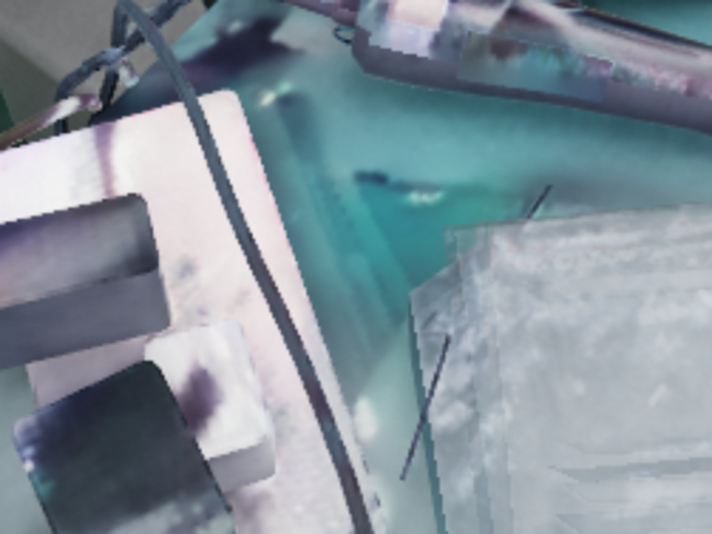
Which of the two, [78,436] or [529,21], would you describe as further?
[529,21]

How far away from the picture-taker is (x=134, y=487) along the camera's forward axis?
0.396 m

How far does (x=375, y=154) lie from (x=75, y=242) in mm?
141

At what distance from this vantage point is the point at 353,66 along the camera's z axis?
55.3 centimetres

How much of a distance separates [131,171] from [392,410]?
0.122 m

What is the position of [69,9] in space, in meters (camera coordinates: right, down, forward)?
(-0.222, -0.199, 1.108)

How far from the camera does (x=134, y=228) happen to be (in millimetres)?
439

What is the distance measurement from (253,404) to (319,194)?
0.410 feet

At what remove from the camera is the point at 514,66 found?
516 millimetres

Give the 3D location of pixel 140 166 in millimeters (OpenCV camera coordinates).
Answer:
(-75, -35, 504)

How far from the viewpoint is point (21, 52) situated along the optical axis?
1105 millimetres

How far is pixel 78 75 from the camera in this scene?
54.3cm

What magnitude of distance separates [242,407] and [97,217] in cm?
7.4

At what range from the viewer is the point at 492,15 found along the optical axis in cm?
51.7

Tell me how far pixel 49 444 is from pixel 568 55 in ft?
0.763

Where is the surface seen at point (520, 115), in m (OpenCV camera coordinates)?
(0.062, -0.057, 0.546)

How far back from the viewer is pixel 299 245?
52.1cm

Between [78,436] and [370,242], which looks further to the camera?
[370,242]

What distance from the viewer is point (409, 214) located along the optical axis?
0.528 meters

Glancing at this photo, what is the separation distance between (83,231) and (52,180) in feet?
0.227
